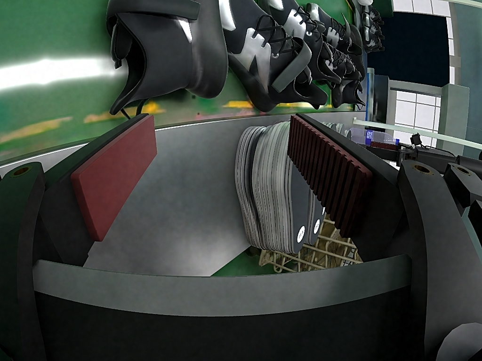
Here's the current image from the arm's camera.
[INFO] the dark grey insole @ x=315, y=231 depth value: 43.0 centimetres
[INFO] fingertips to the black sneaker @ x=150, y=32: 12.4 centimetres
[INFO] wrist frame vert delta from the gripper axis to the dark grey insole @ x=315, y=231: 25.2 centimetres down
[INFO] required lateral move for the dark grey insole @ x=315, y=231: right
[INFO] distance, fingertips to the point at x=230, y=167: 21.8 centimetres
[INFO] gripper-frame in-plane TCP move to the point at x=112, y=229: 11.6 centimetres to the left; 10.6 centimetres down
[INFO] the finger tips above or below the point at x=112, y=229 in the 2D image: above
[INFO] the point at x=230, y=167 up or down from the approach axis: down
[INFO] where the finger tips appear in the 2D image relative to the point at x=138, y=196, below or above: above
